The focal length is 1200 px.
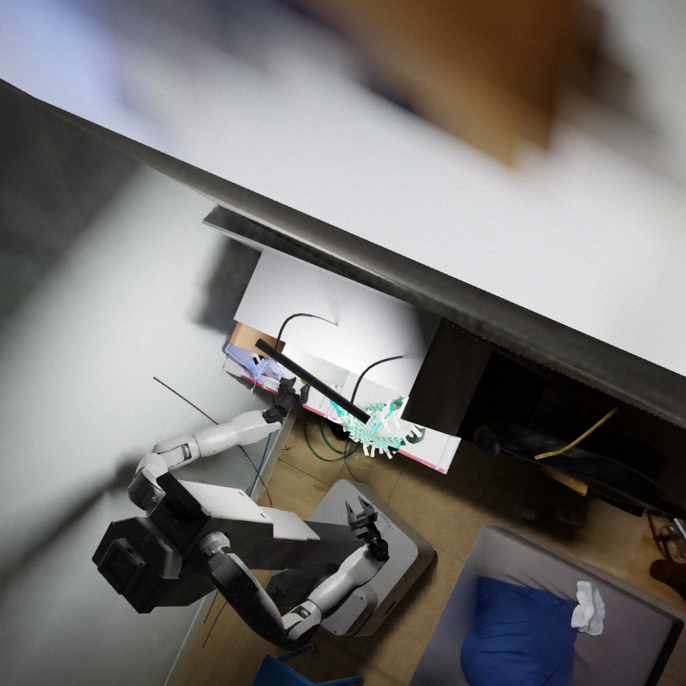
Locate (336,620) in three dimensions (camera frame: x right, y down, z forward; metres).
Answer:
(-0.026, 1.141, 4.932)

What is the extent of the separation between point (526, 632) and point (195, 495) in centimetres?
160.0

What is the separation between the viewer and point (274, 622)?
3.976 m

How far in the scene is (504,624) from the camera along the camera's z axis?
4749 millimetres

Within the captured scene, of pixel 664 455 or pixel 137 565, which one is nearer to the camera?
pixel 137 565

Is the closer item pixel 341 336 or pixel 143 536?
pixel 143 536

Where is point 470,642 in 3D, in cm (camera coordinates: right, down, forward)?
(50.8, 119.3, 476.4)

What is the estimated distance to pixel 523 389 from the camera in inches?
193.42

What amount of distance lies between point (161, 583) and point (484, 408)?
1.507 meters

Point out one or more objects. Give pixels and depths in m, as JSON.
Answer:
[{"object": "blue cloth", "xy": [518, 636], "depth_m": 4.713}, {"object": "crumpled white tissue", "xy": [583, 598], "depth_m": 4.627}]

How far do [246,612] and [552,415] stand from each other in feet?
5.470

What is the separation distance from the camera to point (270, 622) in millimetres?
3962

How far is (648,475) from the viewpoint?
4757 mm

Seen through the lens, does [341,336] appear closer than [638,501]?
Yes

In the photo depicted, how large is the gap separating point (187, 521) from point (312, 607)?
0.620 meters

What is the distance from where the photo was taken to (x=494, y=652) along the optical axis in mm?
4742

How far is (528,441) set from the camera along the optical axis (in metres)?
4.429

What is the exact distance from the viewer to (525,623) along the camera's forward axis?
185.56 inches
